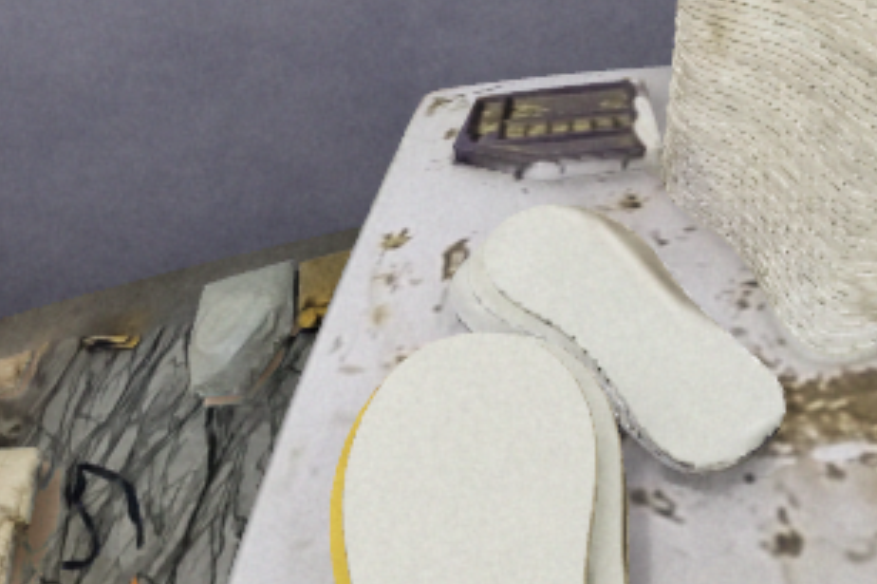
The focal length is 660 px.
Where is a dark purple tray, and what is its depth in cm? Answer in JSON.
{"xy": [605, 126], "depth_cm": 39.8}
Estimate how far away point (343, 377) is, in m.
0.31
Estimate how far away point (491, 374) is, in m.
0.21
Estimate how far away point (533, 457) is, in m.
0.18
